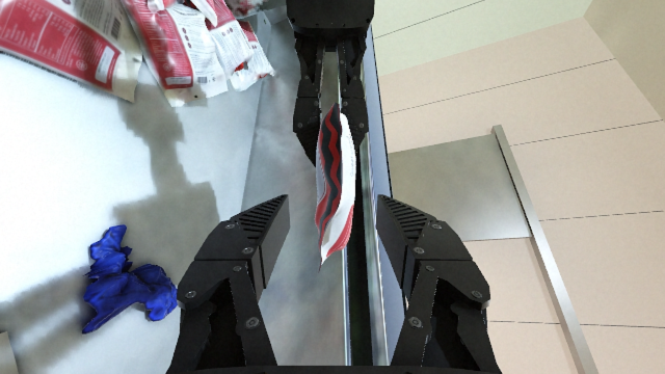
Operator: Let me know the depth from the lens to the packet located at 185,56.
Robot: ~0.376 meters
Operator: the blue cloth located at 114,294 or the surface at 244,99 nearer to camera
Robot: The blue cloth located at 114,294
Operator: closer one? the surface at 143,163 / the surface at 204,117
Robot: The surface at 143,163
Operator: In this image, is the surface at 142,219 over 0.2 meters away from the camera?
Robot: Yes
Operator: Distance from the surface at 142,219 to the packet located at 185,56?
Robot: ~0.275 meters
